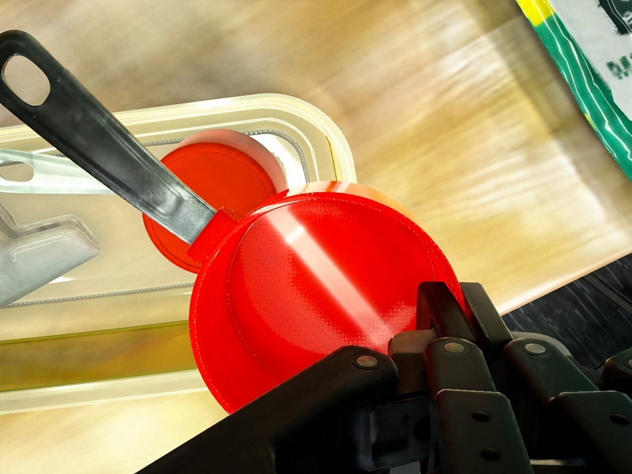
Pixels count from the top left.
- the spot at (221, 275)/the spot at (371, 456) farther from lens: spot at (221, 275)
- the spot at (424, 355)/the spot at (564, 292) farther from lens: spot at (564, 292)
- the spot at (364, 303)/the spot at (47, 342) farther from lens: spot at (47, 342)
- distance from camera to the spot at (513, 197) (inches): 11.5
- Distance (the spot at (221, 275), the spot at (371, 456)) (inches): 3.2
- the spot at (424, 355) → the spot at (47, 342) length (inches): 9.2
